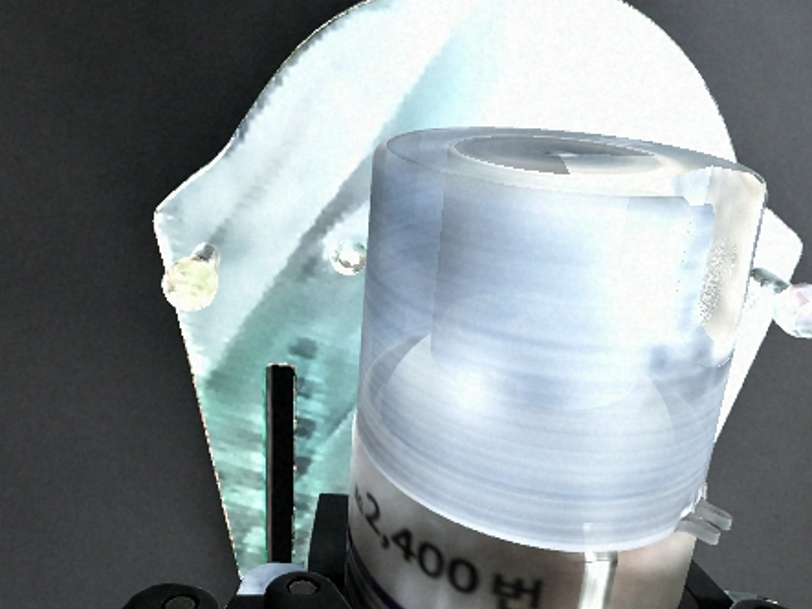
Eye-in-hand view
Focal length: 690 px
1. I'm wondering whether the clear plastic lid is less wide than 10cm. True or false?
true
